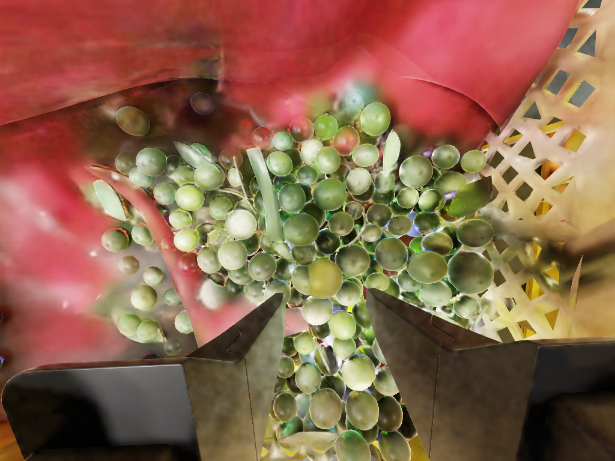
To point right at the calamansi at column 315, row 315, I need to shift 0.1 inches left and 1.2 inches down.
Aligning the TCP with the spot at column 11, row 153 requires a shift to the left.
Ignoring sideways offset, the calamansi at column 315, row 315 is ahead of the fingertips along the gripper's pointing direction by 1.4 inches.
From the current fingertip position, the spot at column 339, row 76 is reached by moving 0.5 inches right, 4.8 inches up and 2.6 inches forward.
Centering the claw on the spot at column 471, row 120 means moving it 4.0 inches right and 3.8 inches up.
